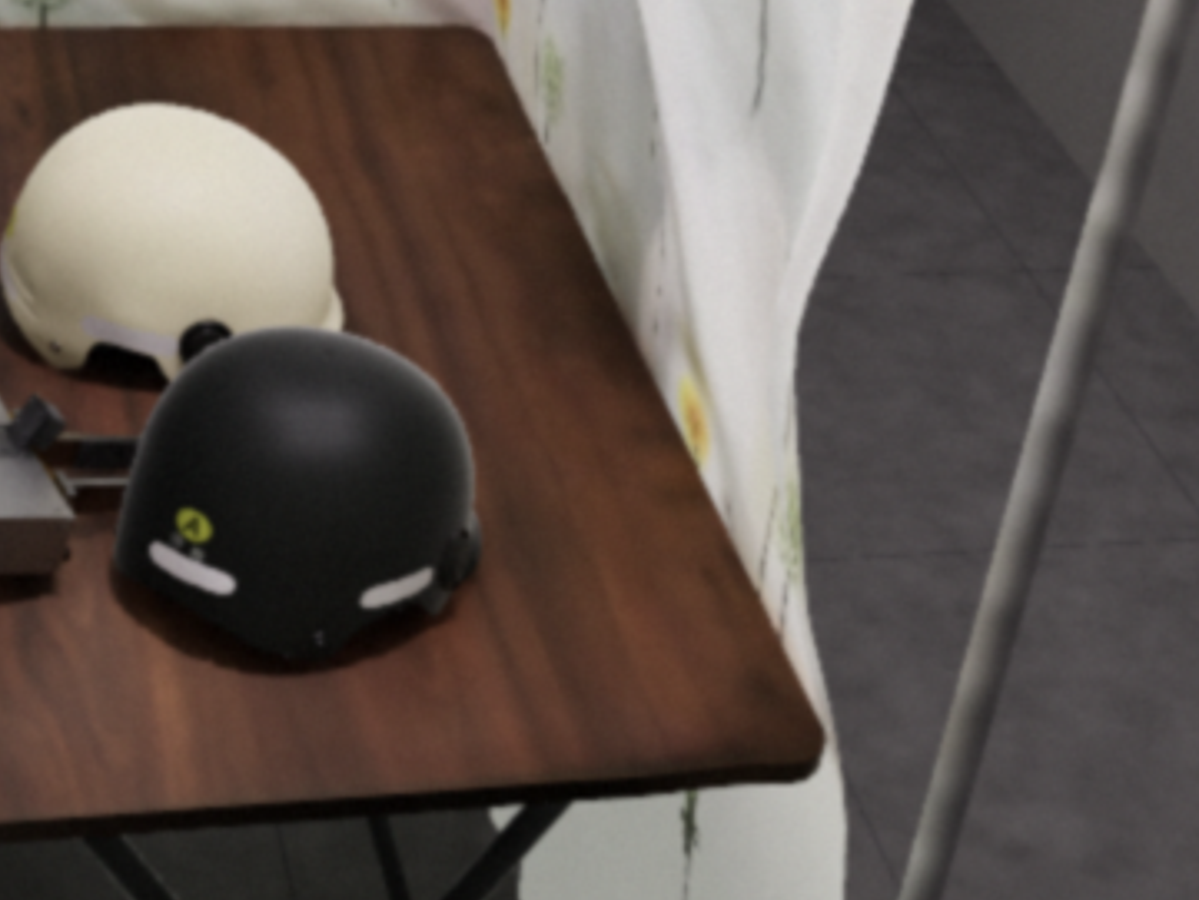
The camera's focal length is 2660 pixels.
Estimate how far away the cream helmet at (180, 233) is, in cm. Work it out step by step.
Physical span ≈ 23.3 cm
Edge pixels: (3, 286), (311, 195)
Span in the image = √((311 - 3)² + (286 - 195)²) = 321 px
Distance from the camera = focal length · physical span / span in the image = 2660 · 23.3 / 321 = 193.1 cm
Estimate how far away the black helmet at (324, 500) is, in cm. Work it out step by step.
Physical span ≈ 22.7 cm
Edge pixels: (156, 406), (464, 578)
Span in the image = √((464 - 156)² + (578 - 406)²) = 353 px
Distance from the camera = focal length · physical span / span in the image = 2660 · 22.7 / 353 = 171.1 cm
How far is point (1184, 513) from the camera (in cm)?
321.8
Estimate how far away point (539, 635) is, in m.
1.731
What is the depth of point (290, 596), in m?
1.648
